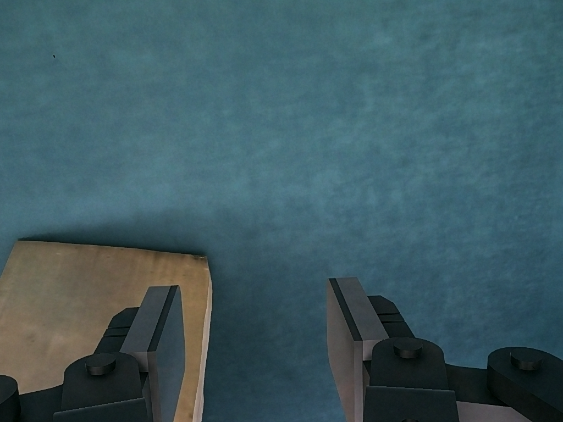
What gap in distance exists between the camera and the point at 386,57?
37.6 centimetres

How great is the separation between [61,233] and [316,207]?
0.17 meters

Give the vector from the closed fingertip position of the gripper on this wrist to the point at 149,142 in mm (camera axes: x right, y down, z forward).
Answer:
(-76, -70, 251)

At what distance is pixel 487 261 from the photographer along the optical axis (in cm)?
46.9

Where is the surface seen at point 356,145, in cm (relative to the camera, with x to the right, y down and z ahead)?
(4.7, -4.1, 40.9)

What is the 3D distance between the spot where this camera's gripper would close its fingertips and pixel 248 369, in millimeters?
388

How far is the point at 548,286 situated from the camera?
486 mm

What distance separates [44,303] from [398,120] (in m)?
0.24

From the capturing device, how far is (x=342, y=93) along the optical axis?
1.273 feet

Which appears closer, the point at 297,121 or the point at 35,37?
the point at 35,37

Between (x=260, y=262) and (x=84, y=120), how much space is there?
0.508 ft

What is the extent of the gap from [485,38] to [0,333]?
1.058ft

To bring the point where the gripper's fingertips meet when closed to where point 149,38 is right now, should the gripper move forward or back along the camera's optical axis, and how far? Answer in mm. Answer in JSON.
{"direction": "forward", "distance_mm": 213}

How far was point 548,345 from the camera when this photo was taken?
1.717 ft

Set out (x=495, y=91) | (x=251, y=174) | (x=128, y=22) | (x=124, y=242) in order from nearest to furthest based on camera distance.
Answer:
1. (x=128, y=22)
2. (x=495, y=91)
3. (x=251, y=174)
4. (x=124, y=242)

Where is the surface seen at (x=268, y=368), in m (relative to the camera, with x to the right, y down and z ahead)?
(-0.011, 0.127, 0.525)

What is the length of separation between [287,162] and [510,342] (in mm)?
247

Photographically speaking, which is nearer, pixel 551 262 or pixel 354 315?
pixel 354 315

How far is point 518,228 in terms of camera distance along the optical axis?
0.45 meters

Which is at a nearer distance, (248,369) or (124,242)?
(124,242)

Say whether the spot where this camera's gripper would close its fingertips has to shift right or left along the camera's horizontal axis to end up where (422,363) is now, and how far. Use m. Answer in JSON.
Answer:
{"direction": "right", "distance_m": 0.029}

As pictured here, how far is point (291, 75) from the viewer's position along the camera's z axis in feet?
1.25

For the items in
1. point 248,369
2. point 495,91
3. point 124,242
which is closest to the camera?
point 495,91

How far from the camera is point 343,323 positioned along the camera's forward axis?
0.13m

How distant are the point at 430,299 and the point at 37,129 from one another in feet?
0.98

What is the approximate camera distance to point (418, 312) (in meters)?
0.50

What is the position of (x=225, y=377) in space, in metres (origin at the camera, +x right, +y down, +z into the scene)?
(-0.045, 0.135, 0.529)
